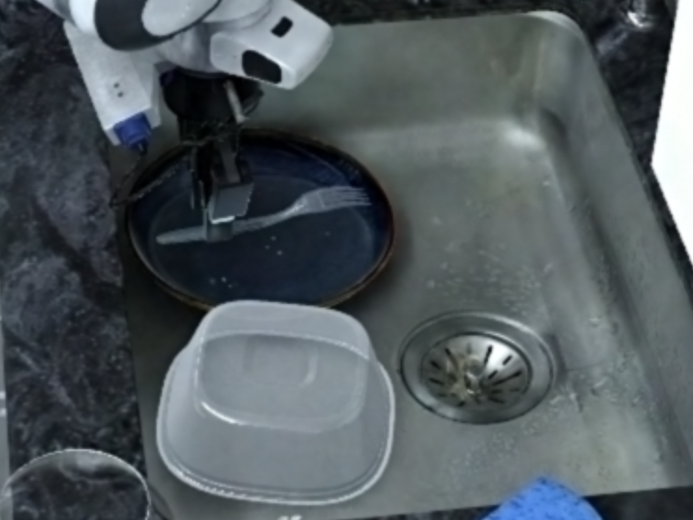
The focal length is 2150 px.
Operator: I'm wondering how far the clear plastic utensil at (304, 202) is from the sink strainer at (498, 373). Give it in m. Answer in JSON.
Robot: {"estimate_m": 0.21}
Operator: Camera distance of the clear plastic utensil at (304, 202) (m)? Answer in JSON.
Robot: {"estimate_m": 1.75}
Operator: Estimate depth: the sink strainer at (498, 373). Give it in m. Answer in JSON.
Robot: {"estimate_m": 1.68}
